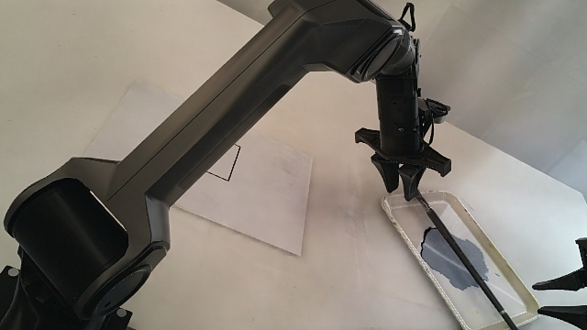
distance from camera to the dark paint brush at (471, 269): 78.7 centimeters.
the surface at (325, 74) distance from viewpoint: 106.0 centimeters.
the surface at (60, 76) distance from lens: 71.4 centimeters.
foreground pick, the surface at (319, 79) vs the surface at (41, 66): The surface at (41, 66).
